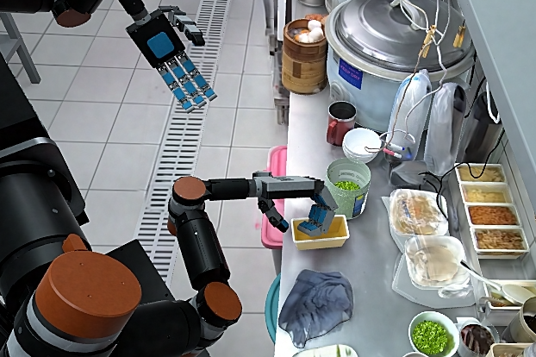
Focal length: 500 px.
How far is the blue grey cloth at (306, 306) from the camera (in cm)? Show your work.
True span ≈ 19.6 cm
Edge pixels: (278, 324), (348, 280)
Span in the image = √((348 − 278)² + (324 − 280)²) = 83 px
Depth = focal length × true span ÷ span in the image = 500 × 19.6 ÷ 83 = 118.1 cm
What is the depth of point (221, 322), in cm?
91.7
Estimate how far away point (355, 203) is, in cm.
128.9
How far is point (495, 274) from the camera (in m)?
1.238
